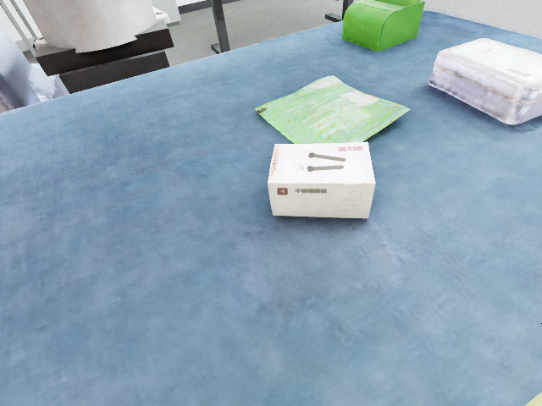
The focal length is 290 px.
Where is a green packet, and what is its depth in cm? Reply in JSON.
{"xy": [343, 114], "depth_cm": 23.7}
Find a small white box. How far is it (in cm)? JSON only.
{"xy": [320, 183], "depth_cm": 15.7}
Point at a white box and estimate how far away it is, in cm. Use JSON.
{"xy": [505, 94], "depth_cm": 21.6}
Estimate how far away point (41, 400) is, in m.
0.124
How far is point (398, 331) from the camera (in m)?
0.129
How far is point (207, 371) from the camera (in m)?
0.125
